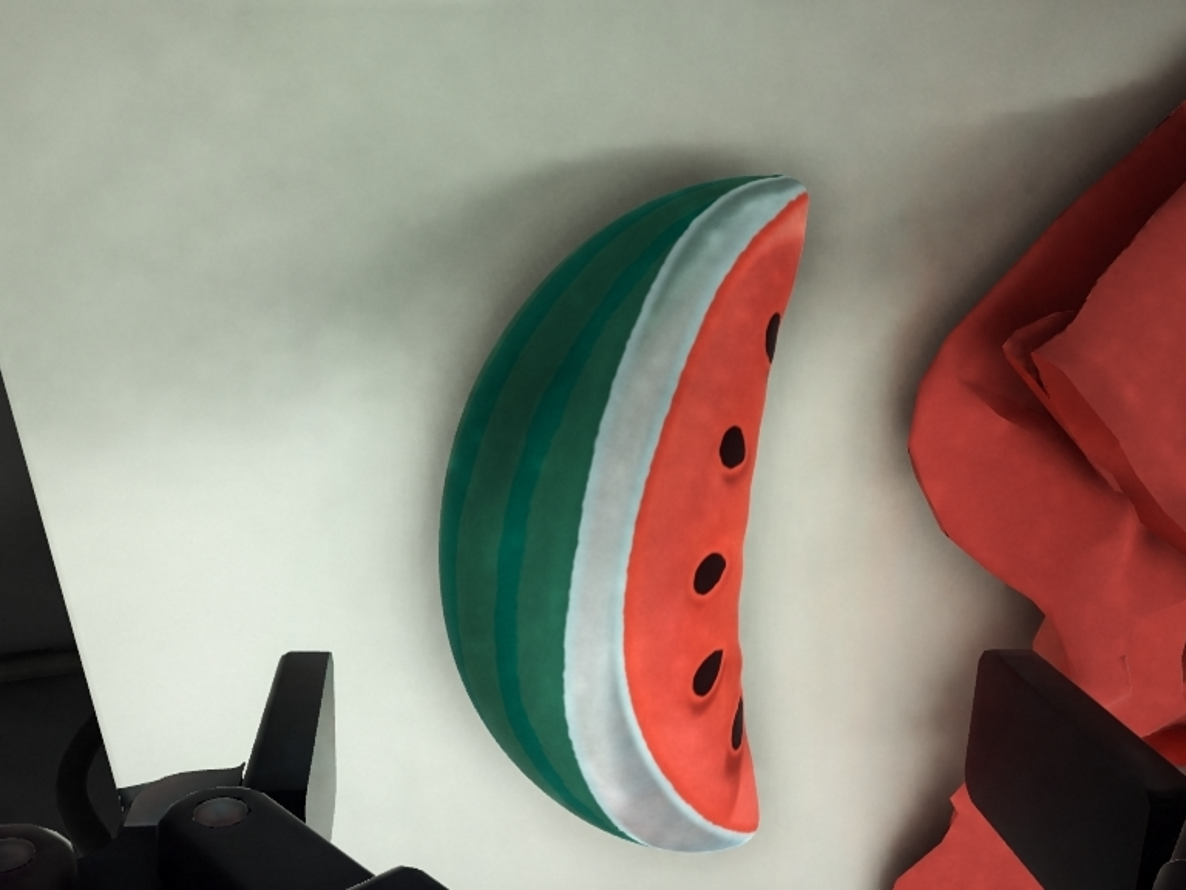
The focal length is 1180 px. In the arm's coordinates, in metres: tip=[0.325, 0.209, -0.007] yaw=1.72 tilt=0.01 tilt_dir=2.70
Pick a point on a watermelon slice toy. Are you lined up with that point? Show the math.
Watermelon slice toy: at (641, 404)
Going straight down, the gripper lands at: (611, 615)
Gap right in the picture ≈ 0.005 m
Gap up in the picture ≈ 0.034 m
Picture right, in the arm's axes = (cos(yaw), sin(yaw)) = (cos(1.72), sin(1.72)) = (-0.149, 0.989)
Picture up, in the arm's axes = (-sin(yaw), cos(yaw)) = (-0.989, -0.149)
Move = gap right × picture right + gap up × picture up = 0.005 × (-0.149, 0.989) + 0.034 × (-0.989, -0.149) = (-0.034, 0.000) m
New position = tip + move = (0.325, 0.209) + (-0.034, 0.000) = (0.291, 0.209) m
Length of the move = √((-0.034)² + 0.000²) = 0.034 m
Lined up (within 0.02 m)? 0.034 ≥ 0.02, so no
